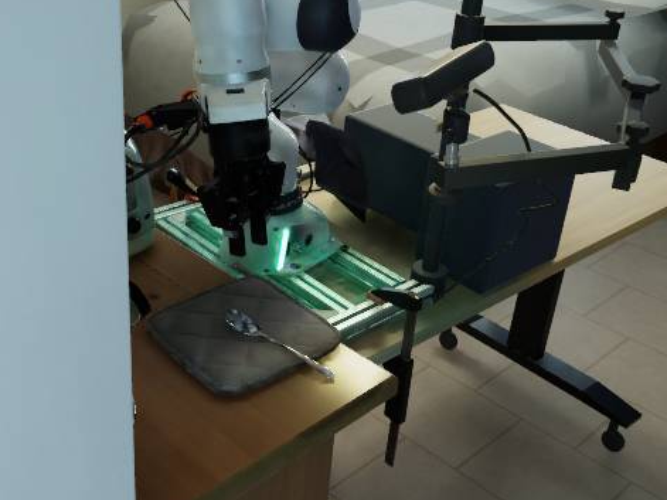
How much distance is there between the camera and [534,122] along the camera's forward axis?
2.368 m

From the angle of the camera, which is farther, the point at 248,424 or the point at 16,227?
the point at 248,424

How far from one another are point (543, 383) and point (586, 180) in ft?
2.648

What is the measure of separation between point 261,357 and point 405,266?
57.9 cm

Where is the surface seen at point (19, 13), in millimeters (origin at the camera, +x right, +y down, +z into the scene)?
(-154, -116, 420)

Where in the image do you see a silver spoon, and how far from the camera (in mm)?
(237,316), 1185 mm

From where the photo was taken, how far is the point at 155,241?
1380 millimetres

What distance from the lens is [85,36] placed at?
453 millimetres

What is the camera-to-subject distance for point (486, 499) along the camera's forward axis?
2.209 m

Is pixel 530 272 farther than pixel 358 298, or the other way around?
pixel 530 272

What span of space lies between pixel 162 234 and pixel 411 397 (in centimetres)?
131.2

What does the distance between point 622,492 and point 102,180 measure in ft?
6.813

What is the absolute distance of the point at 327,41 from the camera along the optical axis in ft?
3.377

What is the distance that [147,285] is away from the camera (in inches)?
49.97

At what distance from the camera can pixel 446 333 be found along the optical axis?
2711 millimetres

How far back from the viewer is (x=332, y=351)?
1165 millimetres

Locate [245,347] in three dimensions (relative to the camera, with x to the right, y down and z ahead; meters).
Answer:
(-0.114, 0.127, 1.141)

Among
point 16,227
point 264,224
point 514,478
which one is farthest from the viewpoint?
point 514,478

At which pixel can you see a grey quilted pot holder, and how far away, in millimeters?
[198, 342], 1143 millimeters
